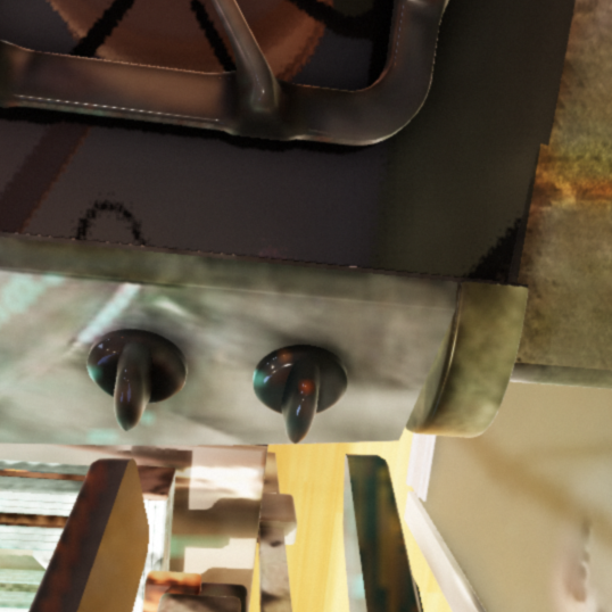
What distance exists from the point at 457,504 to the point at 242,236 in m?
0.944

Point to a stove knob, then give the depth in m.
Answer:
(305, 391), 0.237 m

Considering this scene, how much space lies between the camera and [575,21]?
232mm

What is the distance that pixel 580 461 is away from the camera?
0.686m

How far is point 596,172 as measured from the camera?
24.3 centimetres

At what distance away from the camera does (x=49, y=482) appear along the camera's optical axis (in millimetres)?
317

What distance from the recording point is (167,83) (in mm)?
196

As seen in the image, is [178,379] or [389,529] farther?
[178,379]

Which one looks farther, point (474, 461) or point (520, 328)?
point (474, 461)

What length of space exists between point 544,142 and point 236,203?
0.135 metres

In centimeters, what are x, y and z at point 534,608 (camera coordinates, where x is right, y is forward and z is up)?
(31.3, 75.4, -41.5)

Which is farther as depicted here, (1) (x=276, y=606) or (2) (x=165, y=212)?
(1) (x=276, y=606)

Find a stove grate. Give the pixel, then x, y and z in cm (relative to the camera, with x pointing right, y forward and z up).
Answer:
(405, 88), at (3.7, 20.4, 8.1)

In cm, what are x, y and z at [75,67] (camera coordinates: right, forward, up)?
(-8.2, 19.2, 8.4)

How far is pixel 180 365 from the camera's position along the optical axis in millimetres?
251

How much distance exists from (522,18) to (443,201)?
0.262ft

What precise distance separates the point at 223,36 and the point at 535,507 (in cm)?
76.7

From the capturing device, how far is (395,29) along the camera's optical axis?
20.5 centimetres

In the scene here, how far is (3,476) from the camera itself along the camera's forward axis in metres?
0.331
